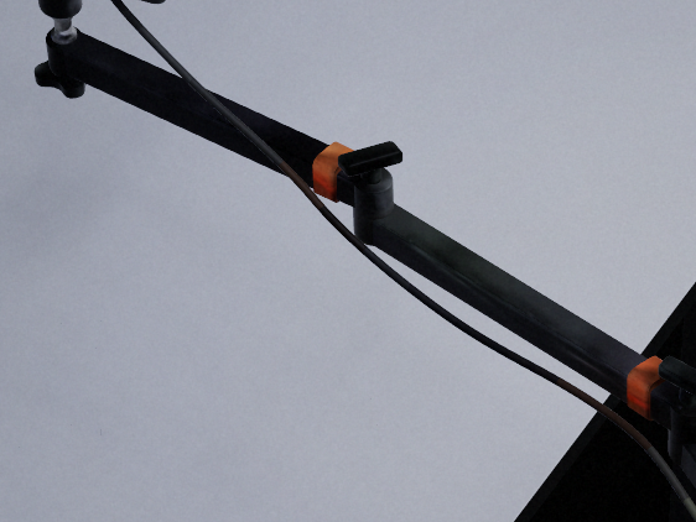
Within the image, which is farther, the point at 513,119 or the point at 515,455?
the point at 513,119

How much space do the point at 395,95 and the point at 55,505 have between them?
424 mm

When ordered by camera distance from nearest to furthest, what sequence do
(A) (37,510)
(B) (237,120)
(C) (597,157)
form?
(B) (237,120) → (A) (37,510) → (C) (597,157)

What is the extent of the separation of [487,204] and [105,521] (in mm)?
371

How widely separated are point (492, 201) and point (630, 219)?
0.099 metres

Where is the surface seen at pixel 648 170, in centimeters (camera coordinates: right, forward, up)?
(21.3, 257.1, 6.5)

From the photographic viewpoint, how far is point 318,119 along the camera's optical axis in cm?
260.9

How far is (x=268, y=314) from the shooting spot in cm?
249.8

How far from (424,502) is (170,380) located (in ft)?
0.658

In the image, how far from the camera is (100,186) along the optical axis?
257.4cm

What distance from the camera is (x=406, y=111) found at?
261.1cm

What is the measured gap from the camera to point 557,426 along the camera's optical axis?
7.980 ft

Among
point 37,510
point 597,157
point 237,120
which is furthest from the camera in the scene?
point 597,157

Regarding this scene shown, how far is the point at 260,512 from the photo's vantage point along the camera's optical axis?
2394 millimetres

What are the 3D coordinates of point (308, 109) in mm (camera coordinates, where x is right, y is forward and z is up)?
(-28, 2615, 110)

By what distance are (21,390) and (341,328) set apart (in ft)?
0.731

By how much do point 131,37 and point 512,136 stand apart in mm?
295

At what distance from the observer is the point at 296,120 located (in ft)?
8.557

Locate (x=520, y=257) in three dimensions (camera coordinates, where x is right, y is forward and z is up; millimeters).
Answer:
(120, 2524, 2)

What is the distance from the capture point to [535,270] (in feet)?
8.256

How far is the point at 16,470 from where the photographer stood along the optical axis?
7.942 feet

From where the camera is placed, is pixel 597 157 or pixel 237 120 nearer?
pixel 237 120
